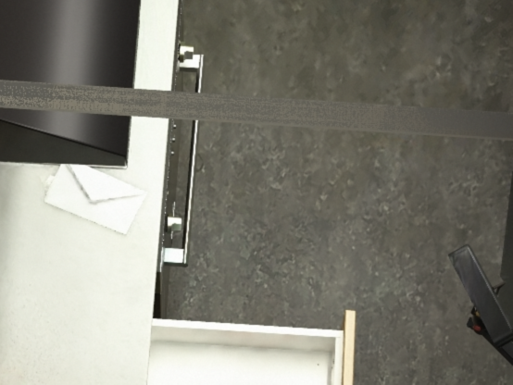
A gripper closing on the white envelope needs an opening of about nine centimetres.
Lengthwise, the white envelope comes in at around seventeen centimetres.
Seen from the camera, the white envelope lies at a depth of three hundred eighty centimetres.
